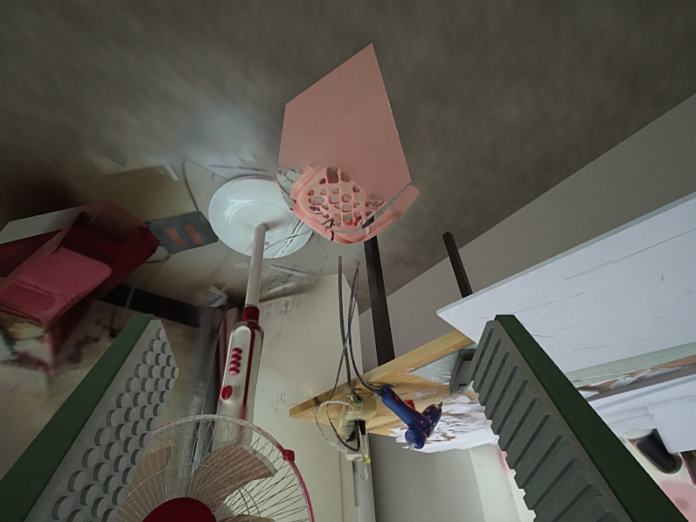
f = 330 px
Question: how far r the fingers from pixel 553,288
Answer: 0.326 m

Question: how far r the fingers from pixel 486,311
Answer: 0.321 m

Question: how far r the fingers from pixel 625,270
Answer: 0.353 m

